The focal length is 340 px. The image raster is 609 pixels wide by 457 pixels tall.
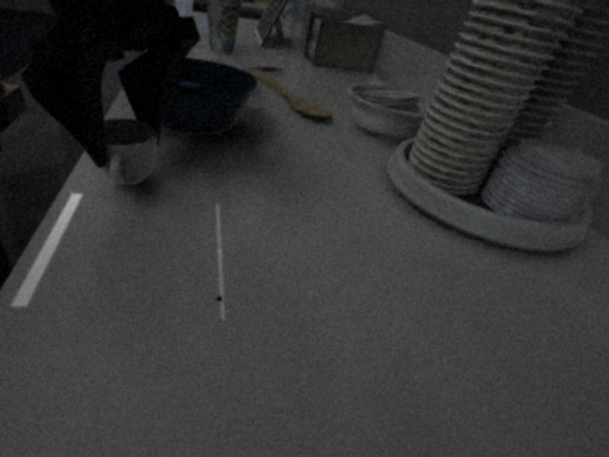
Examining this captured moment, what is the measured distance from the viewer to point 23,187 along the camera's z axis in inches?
63.64

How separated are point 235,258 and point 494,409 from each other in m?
0.20

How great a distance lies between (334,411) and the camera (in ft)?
0.65

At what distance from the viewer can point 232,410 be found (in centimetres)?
18.6

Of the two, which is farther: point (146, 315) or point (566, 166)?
point (566, 166)

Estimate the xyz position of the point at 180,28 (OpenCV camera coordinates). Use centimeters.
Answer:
(-10.1, -16.1, 27.0)

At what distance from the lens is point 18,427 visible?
157 mm

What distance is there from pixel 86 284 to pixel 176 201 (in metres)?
0.12

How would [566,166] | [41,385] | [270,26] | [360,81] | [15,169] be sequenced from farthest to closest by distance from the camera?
1. [15,169]
2. [270,26]
3. [360,81]
4. [566,166]
5. [41,385]

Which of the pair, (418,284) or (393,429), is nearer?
(393,429)

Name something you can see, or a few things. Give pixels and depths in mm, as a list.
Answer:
- napkin holder [354, 53]: 932 mm
- small cup [127, 140]: 339 mm
- paper cup [222, 15]: 801 mm
- small round container [393, 97]: 626 mm

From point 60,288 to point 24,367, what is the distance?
2.31 inches

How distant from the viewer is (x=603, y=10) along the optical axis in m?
0.35

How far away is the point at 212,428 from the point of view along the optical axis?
17.7cm

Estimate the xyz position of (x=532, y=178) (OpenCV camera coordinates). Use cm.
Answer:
(22.3, -5.0, 36.3)

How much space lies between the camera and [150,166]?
1.063 ft

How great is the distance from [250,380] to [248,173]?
0.833ft

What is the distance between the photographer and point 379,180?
446mm
